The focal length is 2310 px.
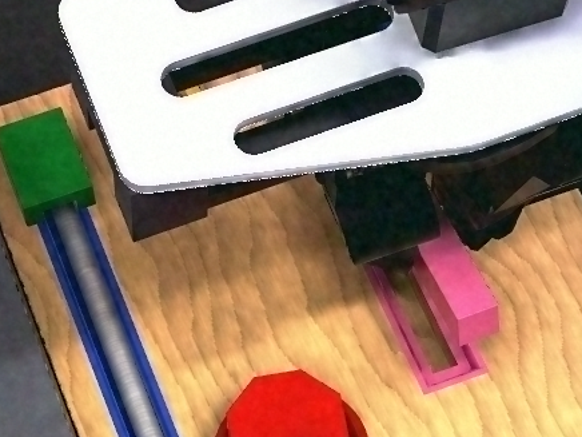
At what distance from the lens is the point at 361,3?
42.5cm

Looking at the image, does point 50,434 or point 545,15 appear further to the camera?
point 50,434

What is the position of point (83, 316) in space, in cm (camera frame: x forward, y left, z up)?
(55.7, 5.0, -2.4)

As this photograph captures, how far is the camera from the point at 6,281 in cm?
55.5

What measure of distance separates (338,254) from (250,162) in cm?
15.0

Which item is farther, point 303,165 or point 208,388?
point 208,388

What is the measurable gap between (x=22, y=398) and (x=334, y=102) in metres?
0.144

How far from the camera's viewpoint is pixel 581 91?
1.371 feet

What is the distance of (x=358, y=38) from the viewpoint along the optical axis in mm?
428

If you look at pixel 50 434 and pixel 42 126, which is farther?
pixel 42 126

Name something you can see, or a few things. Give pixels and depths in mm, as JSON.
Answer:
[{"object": "long rod", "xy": [90, 277], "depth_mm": 556}]

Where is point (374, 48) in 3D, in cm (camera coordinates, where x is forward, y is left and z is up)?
(42.0, -1.5, 3.1)

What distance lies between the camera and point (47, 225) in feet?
1.859

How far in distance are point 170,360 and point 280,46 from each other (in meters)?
0.127

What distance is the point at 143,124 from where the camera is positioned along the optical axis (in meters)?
0.412

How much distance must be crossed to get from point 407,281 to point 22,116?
106mm

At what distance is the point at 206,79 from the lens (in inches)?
17.25

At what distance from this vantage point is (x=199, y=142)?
16.18 inches
